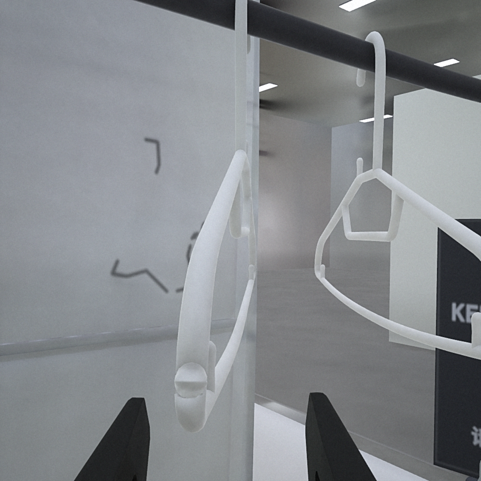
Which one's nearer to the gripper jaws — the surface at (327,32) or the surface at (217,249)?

the surface at (217,249)

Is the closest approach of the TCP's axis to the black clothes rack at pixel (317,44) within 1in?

nope

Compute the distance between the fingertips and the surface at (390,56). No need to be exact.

approx. 13in

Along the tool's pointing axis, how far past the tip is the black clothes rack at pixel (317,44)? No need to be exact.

approx. 11in

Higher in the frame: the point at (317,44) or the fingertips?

the point at (317,44)

